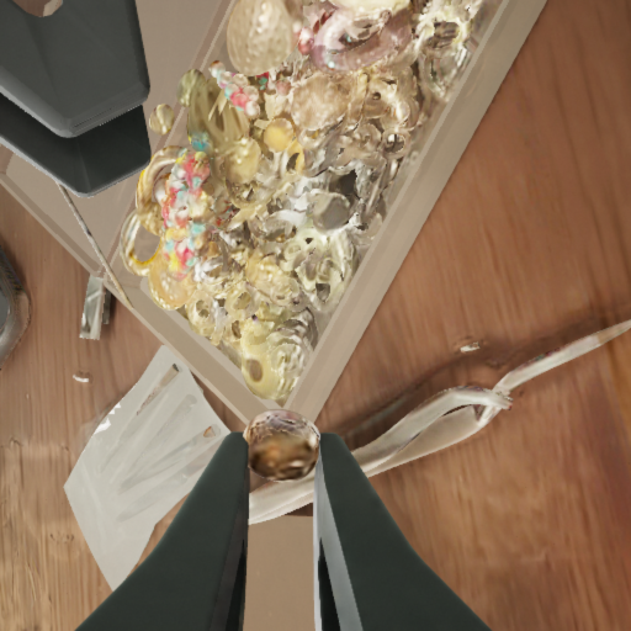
Question: Camera-to-point at (393,409) range? Answer in millimetres.
Answer: 194 mm

Question: Estimate how far from the lens the shiny rounded earring at (287,438) is. Answer in millimetres.
Answer: 99 mm

Question: Is the point at (68,626) more in the foreground than the multicoloured bead bracelet at (197,245)? Write 1 for yes and 0 for no.
Answer: 0

Question: Is the point at (28,105) nearer the camera than the point at (271,249), or is it the reverse?
Answer: the point at (28,105)

Question: Give the depth of the point at (409,374) relative to the camera. Answer in millimetres.
Answer: 193 mm

Question: What's the distance from my viewpoint to the point at (142,374)? Answer in millimetres.
Answer: 251 mm

Question: Estimate, in the real 3D scene, the distance from the multicoloured bead bracelet at (197,245) to the shiny rounded earring at (287,438). Answer in millimetres.
Answer: 111 mm

